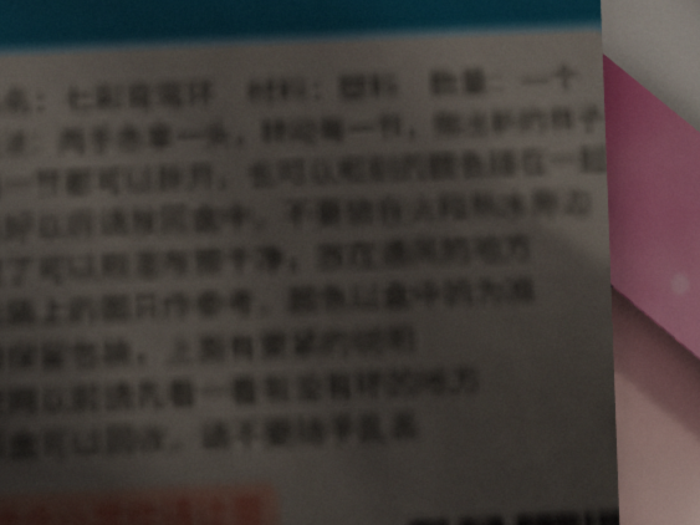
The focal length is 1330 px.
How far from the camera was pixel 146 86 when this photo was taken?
125 millimetres

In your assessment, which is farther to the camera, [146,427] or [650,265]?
[650,265]

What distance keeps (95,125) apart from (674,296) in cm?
7.1

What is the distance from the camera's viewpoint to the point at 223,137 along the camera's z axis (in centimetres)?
12.5

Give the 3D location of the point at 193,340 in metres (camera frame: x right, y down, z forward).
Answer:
(-0.014, 0.007, 0.123)

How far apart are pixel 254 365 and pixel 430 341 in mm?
16

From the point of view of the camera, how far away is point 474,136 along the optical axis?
4.99 inches

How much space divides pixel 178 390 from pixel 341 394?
15 millimetres

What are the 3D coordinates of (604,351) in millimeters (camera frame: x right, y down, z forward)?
(23, 8, 126)

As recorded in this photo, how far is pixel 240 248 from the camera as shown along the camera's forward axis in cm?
12.4

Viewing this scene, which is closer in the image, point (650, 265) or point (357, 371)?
point (357, 371)

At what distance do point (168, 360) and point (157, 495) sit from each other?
12mm

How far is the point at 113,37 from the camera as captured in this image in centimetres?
12.5

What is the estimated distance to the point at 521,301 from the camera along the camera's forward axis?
0.125m

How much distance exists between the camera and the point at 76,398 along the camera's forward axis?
0.398ft

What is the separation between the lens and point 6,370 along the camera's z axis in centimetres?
12.1

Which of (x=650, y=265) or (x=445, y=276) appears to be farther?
(x=650, y=265)

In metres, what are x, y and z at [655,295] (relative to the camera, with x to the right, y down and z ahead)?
(0.035, 0.004, 0.155)

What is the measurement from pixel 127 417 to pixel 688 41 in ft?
0.326

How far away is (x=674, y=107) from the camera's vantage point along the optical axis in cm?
18.0

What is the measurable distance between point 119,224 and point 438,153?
31 mm
